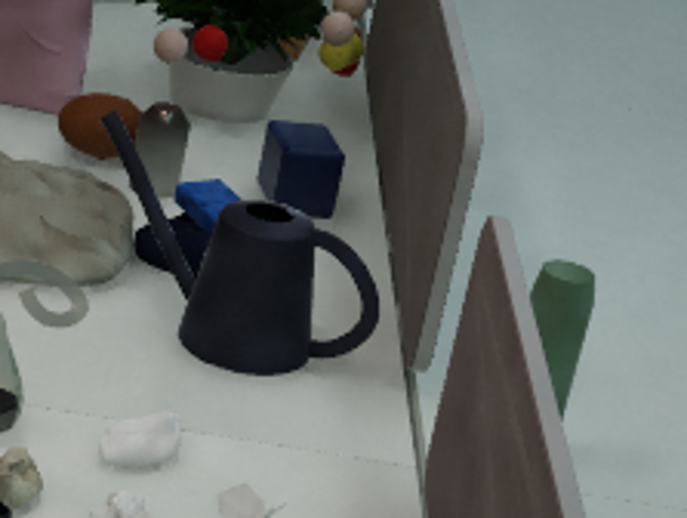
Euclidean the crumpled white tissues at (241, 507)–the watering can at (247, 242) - 1.3 ft
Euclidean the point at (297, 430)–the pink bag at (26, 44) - 3.2 ft
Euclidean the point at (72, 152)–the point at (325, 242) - 2.2 ft
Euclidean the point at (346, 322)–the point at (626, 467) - 1.4 ft
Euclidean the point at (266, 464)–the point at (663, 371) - 2.2 ft
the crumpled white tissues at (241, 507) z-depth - 8.1 ft
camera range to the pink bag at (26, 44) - 11.2 ft
